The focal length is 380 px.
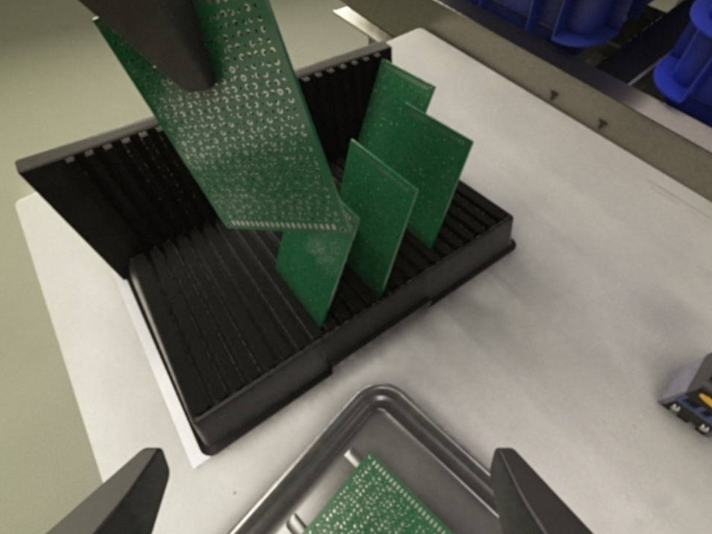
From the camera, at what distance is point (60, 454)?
1015 millimetres

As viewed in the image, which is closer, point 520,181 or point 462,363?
point 462,363

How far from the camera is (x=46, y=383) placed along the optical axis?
1120 mm

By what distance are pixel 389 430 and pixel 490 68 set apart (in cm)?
40.7

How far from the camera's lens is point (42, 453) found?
40.06 inches

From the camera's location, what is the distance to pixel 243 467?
0.220m

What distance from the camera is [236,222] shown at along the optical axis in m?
0.159

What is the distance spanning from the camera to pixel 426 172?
0.246 metres

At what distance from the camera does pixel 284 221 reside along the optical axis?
0.147 metres

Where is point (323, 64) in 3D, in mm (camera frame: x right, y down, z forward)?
(-24, -149, 278)

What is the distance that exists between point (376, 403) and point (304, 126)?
17.4cm

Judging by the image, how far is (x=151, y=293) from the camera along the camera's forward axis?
0.258 metres

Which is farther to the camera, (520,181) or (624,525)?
(520,181)

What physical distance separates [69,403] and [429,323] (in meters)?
1.248

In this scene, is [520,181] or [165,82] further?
[520,181]

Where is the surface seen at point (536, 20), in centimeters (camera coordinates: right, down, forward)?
(18.6, -25.5, 39.1)

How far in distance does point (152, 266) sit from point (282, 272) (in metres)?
0.104
